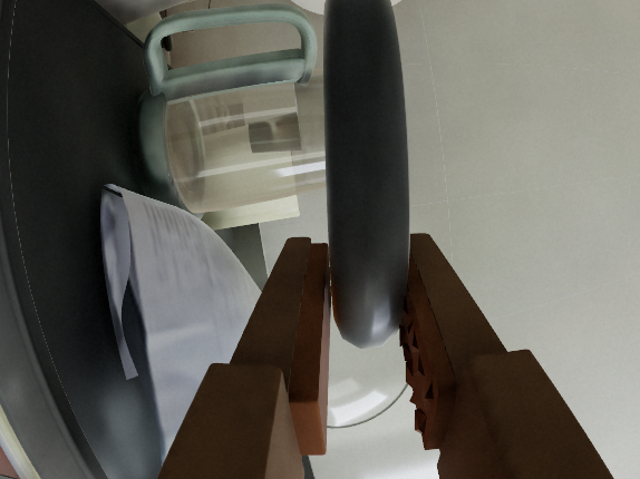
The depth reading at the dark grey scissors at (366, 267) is 4.7cm.
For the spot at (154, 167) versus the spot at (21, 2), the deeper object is the spot at (154, 167).
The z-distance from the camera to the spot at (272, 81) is 30.3cm.
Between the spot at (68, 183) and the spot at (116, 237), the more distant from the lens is the spot at (116, 237).
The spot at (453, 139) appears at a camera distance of 73.1cm.
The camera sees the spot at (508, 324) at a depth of 81.7cm.
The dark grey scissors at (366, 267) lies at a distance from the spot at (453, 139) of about 76.8cm.
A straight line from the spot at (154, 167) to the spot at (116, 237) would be 7.7cm long.
